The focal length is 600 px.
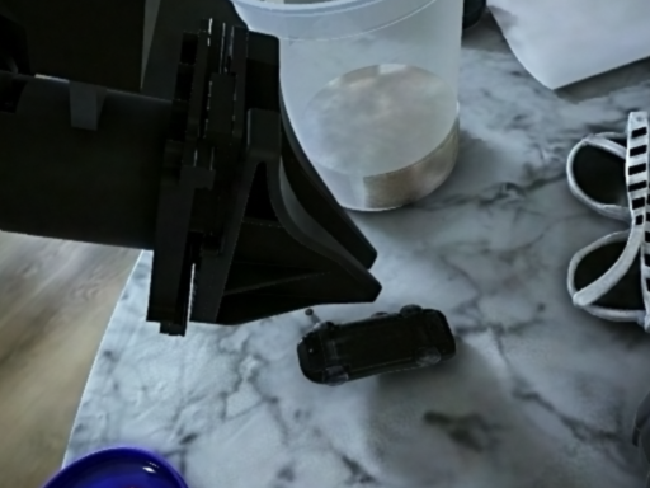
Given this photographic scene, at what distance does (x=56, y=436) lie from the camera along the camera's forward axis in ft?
3.702

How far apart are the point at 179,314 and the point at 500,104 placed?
24.6 cm

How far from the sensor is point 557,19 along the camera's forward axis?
16.12 inches

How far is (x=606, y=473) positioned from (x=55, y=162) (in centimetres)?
23.5

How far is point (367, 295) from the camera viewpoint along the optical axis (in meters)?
0.277

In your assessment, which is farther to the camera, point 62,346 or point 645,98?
point 62,346

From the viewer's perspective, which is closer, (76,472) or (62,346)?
(76,472)

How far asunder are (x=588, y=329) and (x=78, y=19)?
24.3 cm

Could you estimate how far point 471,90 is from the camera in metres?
0.389

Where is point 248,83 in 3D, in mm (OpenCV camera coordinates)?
(-27, -57, 214)

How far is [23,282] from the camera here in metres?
1.399

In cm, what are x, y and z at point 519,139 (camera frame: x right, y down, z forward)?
(11.3, -6.1, 35.6)

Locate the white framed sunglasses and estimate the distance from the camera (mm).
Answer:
[631, 280], 283 mm

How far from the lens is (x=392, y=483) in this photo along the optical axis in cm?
25.3

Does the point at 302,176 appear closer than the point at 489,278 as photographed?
Yes

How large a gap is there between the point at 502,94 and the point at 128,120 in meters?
0.256

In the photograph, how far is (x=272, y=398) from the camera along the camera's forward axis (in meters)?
0.288

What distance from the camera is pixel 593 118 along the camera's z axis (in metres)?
0.354
